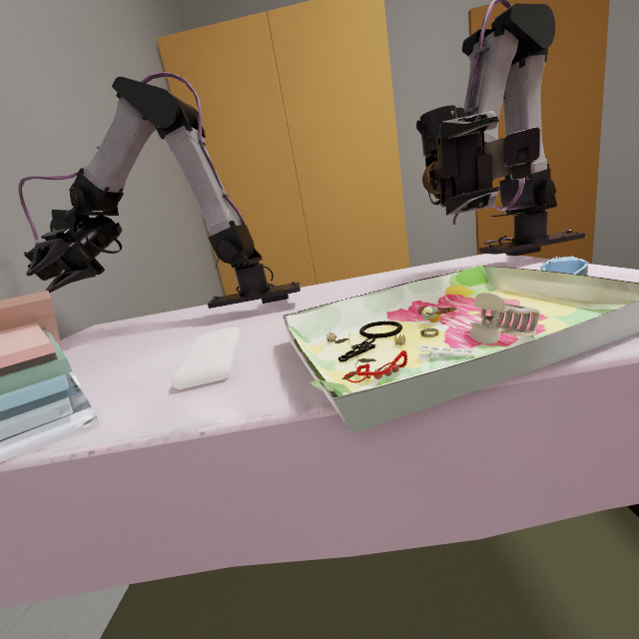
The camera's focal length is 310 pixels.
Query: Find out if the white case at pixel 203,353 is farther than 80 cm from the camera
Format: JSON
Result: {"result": false}
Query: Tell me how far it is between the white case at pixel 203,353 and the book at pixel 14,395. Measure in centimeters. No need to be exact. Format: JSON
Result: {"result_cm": 19}
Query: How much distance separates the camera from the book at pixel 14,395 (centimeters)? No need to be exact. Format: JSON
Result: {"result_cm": 32}
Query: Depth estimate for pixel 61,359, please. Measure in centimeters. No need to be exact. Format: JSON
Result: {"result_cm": 35}
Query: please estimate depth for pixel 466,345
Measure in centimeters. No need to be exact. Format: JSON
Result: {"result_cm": 34}
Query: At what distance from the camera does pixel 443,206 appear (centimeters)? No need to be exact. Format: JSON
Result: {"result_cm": 48}
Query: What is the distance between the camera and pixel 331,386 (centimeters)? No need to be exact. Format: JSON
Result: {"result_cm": 27}
